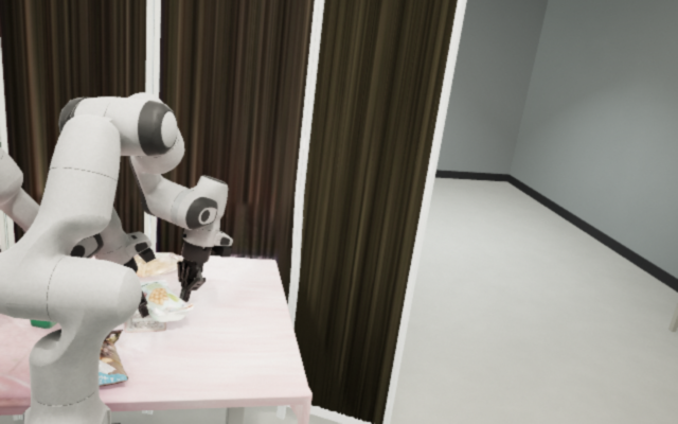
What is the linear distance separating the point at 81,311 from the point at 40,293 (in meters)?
0.07

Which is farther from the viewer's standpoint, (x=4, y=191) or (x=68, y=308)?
(x=4, y=191)

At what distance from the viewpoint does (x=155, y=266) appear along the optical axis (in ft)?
5.96

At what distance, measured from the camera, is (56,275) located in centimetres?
94.7

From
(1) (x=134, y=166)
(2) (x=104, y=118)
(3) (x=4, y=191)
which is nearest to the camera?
(2) (x=104, y=118)

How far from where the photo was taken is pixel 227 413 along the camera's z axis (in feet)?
5.94

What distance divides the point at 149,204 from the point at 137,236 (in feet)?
0.29

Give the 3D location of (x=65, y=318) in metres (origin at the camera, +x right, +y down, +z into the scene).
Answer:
(-0.438, 0.170, 0.952)

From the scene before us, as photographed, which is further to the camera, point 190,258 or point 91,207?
point 190,258

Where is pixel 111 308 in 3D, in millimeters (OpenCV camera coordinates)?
(-364, 155, 952)

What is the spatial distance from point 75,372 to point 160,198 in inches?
21.90

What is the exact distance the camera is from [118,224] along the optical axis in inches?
55.41

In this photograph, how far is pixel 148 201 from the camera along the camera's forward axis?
1.48 metres

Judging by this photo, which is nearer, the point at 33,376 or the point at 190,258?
the point at 33,376

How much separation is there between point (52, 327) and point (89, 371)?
549 mm

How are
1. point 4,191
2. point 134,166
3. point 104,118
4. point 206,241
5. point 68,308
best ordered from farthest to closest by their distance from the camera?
point 206,241 > point 134,166 > point 4,191 > point 104,118 > point 68,308

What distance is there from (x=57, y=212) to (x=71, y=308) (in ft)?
0.52

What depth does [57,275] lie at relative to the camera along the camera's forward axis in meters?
0.95

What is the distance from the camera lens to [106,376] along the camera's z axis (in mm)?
1291

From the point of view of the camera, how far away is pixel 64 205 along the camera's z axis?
38.00 inches

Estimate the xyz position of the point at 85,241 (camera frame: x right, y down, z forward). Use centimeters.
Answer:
(-57.0, 6.5, 133.7)

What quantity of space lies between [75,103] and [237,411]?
1068mm

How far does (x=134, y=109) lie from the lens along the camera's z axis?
108.3 cm
